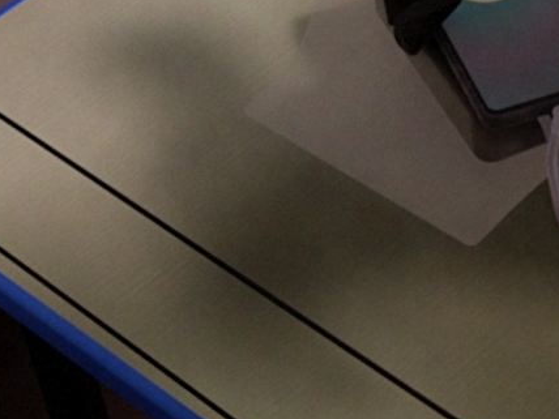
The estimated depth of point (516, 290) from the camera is 92 centimetres.
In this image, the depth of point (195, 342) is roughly 92 centimetres.
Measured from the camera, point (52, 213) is 99 centimetres away.
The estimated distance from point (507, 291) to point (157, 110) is 23 centimetres.
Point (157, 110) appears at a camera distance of 104 centimetres.
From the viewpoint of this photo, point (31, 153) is 102 centimetres away.
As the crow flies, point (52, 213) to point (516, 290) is 25 centimetres.
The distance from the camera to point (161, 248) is 96 centimetres.
